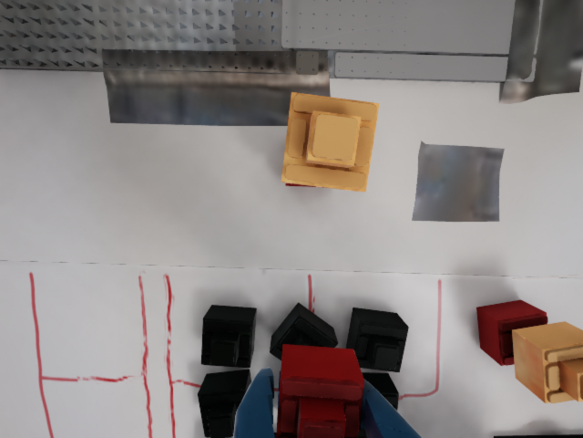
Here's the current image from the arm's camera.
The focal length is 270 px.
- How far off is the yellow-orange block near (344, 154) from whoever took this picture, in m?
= 0.086
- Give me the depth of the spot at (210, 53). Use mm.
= 165
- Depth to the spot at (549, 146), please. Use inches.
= 7.0
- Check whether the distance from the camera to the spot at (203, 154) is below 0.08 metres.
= no
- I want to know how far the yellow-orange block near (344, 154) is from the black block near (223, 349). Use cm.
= 13.5
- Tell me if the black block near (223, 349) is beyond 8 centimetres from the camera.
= yes
